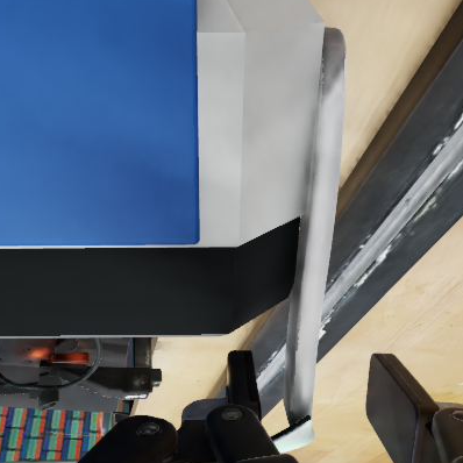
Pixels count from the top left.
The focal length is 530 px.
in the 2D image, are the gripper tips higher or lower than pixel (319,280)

Lower.

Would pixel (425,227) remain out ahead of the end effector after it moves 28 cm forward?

No.

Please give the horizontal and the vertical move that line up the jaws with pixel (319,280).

0.2 cm right; 2.9 cm up.

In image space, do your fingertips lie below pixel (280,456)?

No.

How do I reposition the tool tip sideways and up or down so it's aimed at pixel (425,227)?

9.4 cm right; 1.9 cm up.

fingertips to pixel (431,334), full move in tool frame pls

16.2 cm right; 9.9 cm down; 28.3 cm forward.

